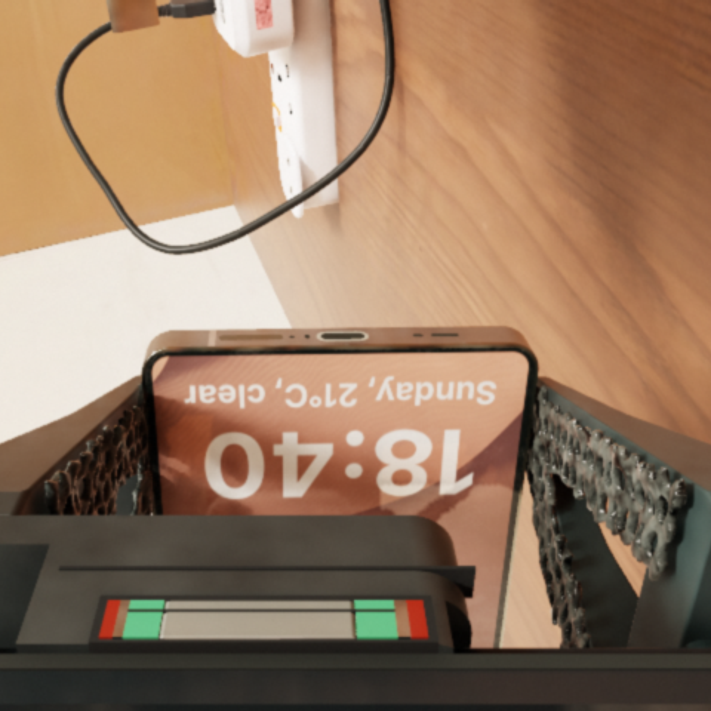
Estimate how far the black charging cable located at (65, 120) sits to the left or right of the gripper tips. (in inches)

Left 5.2 in.

Find the distance between the black charging cable located at (65, 120) and the camera. (in inches)

Around 19.4 in.

